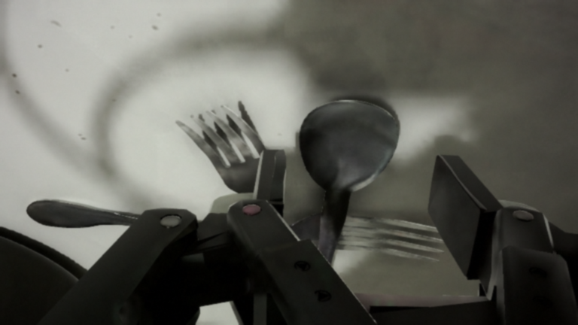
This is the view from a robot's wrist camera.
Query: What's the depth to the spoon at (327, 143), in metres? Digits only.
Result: 0.211
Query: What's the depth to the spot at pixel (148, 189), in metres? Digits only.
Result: 0.231
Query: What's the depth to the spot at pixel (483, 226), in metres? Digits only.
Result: 0.133
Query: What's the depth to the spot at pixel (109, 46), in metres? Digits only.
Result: 0.182
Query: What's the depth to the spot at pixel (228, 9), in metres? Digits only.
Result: 0.173
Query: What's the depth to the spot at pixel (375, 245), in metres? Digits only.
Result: 0.259
